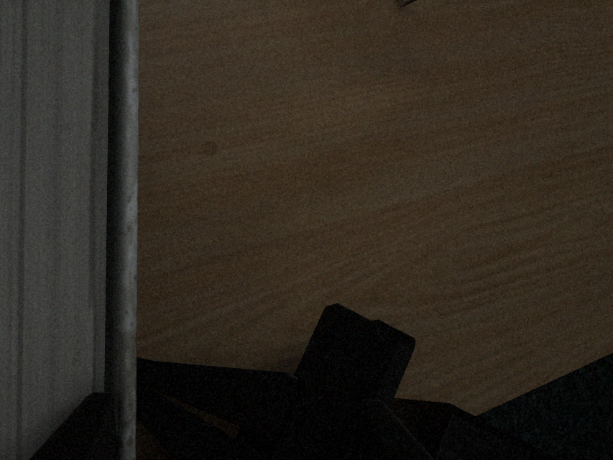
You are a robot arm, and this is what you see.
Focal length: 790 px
Prompt: Does the spot at pixel column 100, row 50 appear on the right-hand side relative to the gripper? Reply YES or NO.
Response: NO.

Prompt: Distance from the end of the fingers to the spot at pixel column 346, row 323, please. (in centimetres)
Response: 13.7 centimetres.

Prompt: distance left right from fingers to the spot at pixel column 381, row 375, in centimetres?
Response: Right: 4.3 centimetres.

Prompt: Would the gripper still be short of the spot at pixel column 100, row 50 after advancing 7 centimetres in the direction it points? Reply YES or NO.
Response: NO.

